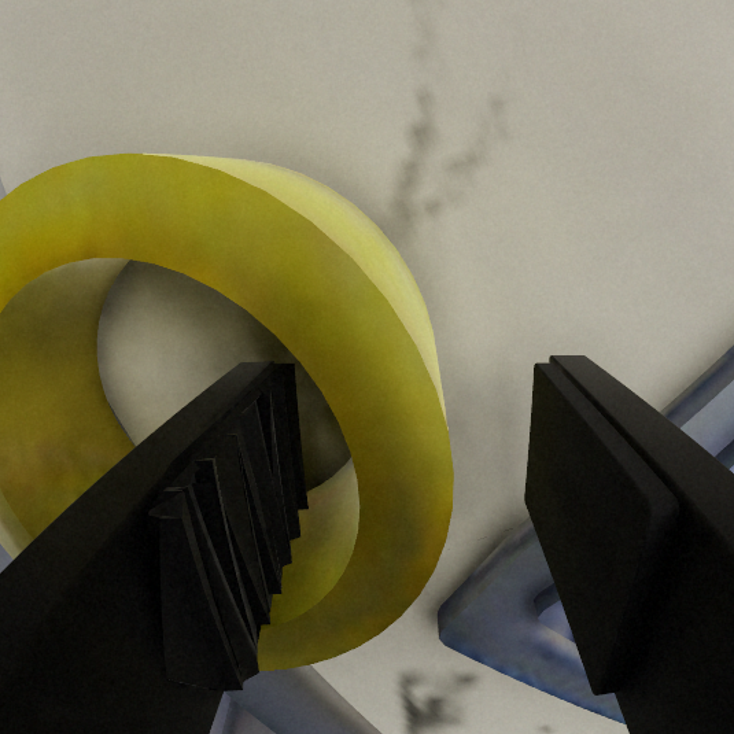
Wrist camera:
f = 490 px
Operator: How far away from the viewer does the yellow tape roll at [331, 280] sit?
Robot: About 57mm
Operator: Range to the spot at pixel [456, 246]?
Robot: About 98mm
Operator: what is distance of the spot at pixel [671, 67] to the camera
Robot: About 78mm
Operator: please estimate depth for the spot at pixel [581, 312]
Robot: About 101mm
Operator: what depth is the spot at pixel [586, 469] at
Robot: About 51mm
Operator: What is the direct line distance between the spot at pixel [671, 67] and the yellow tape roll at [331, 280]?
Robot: About 91mm
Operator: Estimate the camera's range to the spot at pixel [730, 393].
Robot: About 93mm
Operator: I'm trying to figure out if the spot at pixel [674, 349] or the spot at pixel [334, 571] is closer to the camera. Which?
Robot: The spot at pixel [334, 571]
